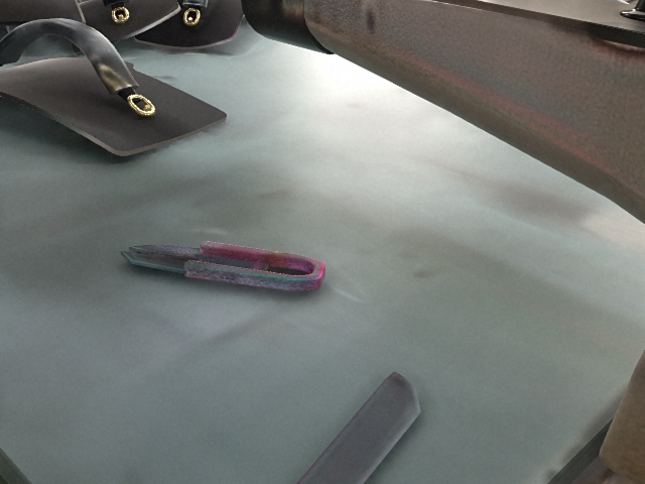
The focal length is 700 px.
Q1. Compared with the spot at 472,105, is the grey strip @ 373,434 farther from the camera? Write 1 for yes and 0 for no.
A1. 0

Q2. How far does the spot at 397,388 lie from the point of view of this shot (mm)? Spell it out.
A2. two hundred seventy-five millimetres

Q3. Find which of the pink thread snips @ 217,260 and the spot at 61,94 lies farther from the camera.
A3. the spot at 61,94

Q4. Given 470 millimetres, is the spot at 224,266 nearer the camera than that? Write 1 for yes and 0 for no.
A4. 1

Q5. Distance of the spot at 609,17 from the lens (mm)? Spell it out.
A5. two hundred sixty-six millimetres

